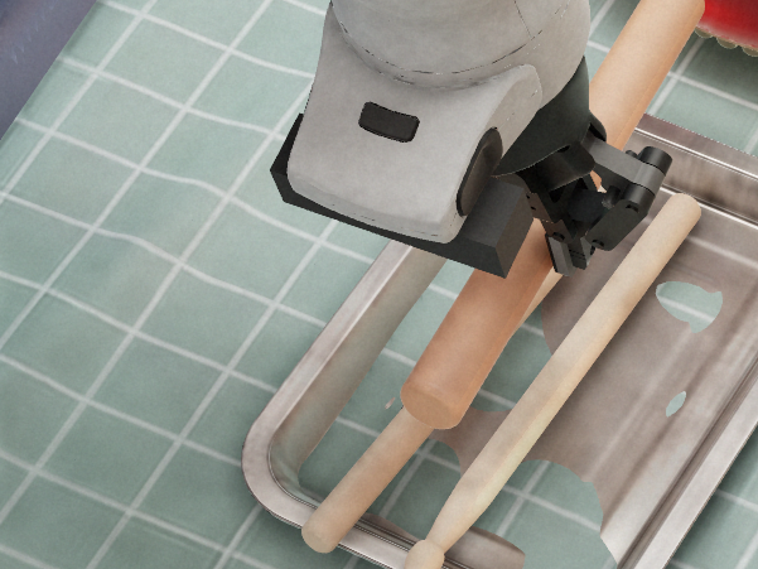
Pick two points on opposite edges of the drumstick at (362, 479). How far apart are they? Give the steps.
Actual size ≈ 1.5 cm
Edge pixels: (350, 469), (379, 493)
Size in the image = sqrt((379 - 350)^2 + (493 - 469)^2) = 38 px
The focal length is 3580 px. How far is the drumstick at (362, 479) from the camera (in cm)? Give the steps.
Depth = focal length * actual size / size in the image = 3580 * 1.5 / 38 = 141.3 cm
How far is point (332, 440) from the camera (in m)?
1.50
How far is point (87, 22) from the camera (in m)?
1.65
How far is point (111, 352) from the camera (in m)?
1.53
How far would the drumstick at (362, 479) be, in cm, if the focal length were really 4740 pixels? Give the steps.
Depth = focal length * actual size / size in the image = 4740 * 1.5 / 38 = 187.1 cm
